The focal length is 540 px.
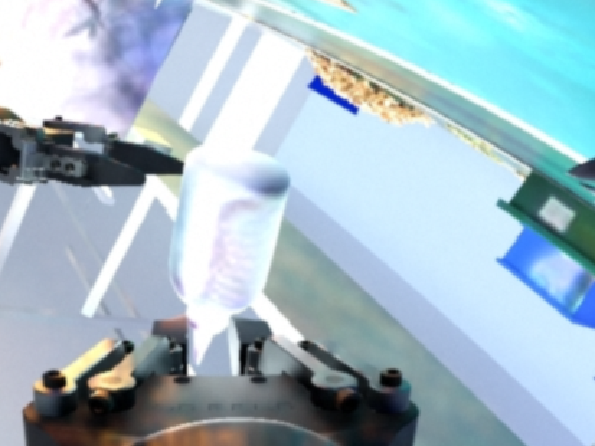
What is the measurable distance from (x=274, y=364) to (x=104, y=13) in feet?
2.820

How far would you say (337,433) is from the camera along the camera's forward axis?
0.110 meters

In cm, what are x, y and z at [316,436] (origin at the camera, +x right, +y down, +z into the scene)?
(0.5, 3.9, 9.4)

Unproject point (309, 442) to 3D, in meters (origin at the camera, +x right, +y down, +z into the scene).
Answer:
(0.003, 0.038, 0.089)

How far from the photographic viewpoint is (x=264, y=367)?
0.157 metres

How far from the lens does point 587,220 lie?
898mm

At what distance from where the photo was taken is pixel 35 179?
30.0 cm

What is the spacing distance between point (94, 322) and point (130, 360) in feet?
6.313

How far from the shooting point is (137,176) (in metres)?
0.293

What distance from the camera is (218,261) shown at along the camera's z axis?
0.188 meters

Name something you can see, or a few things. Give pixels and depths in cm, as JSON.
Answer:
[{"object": "white squeeze bottle", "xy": [215, 209], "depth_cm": 18.1}]

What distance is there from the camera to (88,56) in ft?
2.840

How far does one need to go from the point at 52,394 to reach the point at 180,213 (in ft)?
0.319

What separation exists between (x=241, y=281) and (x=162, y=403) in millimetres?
79

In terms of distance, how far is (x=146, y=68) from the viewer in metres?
0.958
